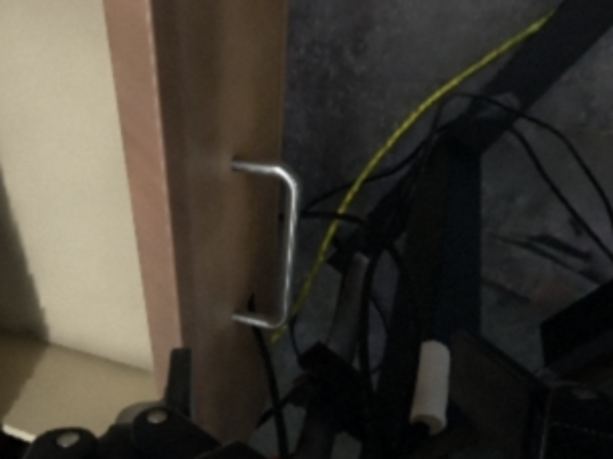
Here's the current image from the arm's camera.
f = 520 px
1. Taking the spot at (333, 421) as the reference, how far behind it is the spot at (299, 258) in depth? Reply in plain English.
Close to 95.0 centimeters.
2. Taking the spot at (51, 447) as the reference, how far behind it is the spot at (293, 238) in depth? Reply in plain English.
Close to 19.1 centimeters.
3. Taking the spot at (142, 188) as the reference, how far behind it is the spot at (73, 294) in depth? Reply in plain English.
Close to 22.4 centimeters.
